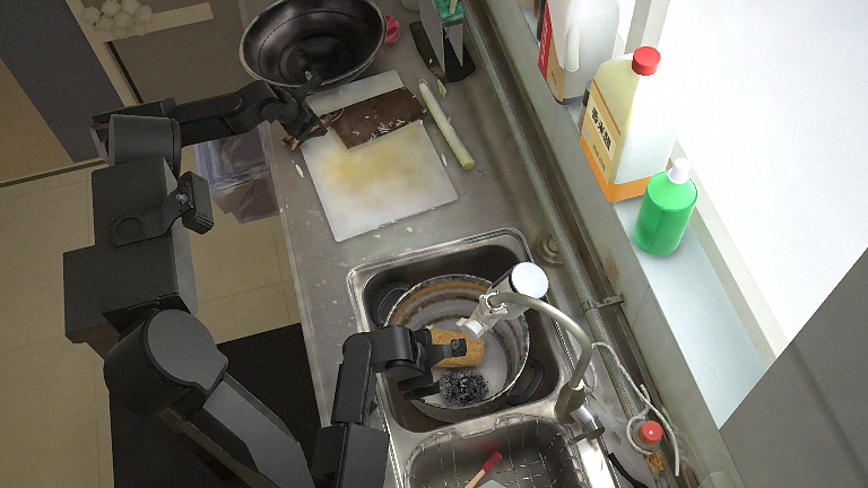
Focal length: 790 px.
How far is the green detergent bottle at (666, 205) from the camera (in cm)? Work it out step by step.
Physical size ≈ 7.9 cm
Edge pixels: (643, 198), (691, 214)
Size in pixels = √((691 − 643)² + (214 − 198)²) = 51 px
Distance from the camera = focal length × physical size / size in pixels = 790 × 7.9 / 51 = 122.4 cm
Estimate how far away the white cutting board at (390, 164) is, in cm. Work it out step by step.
Physical size ≈ 27.7 cm
Edge pixels: (316, 191), (434, 149)
Size in pixels = √((434 − 316)² + (191 − 149)²) = 125 px
Distance from the camera = focal length × physical size / size in pixels = 790 × 27.7 / 125 = 175.1 cm
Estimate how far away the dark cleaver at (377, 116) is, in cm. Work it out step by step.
Physical size ≈ 20.8 cm
Edge pixels: (334, 132), (419, 102)
Size in pixels = √((419 − 334)² + (132 − 102)²) = 90 px
Distance from the camera = focal length × physical size / size in pixels = 790 × 20.8 / 90 = 182.6 cm
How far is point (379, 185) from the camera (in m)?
1.730
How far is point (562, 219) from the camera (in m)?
1.669
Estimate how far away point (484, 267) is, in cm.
172.1
